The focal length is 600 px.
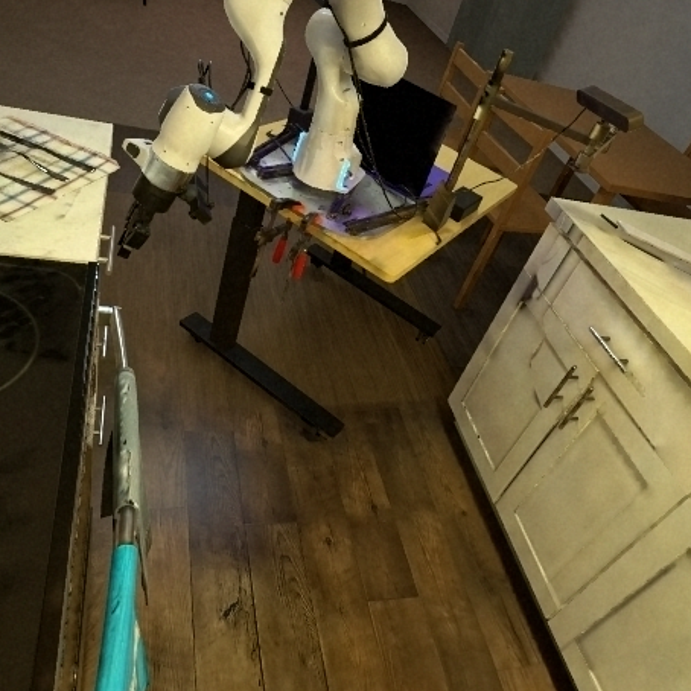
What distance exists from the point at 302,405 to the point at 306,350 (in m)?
0.371

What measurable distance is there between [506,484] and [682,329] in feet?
2.316

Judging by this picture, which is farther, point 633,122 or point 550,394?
point 550,394

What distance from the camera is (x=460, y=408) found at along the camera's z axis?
2.029 meters

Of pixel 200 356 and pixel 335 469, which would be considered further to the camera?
pixel 200 356

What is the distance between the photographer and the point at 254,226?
169.9 centimetres

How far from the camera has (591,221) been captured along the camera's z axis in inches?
61.82

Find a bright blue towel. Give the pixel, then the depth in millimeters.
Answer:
[128, 676], 655 millimeters

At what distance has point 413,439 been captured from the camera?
210.0 cm

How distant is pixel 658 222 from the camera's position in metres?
1.699

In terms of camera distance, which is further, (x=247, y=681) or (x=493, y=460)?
(x=493, y=460)

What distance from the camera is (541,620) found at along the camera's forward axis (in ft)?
5.655

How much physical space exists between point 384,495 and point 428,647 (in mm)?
455

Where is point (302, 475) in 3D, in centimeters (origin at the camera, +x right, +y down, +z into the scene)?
(-13.5, 40.1, 185.1)

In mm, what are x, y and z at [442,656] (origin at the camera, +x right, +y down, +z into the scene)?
(248, 801, 1562)

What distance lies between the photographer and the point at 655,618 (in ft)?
4.229

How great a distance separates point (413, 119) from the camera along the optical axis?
1639 mm

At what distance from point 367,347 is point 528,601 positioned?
1067mm
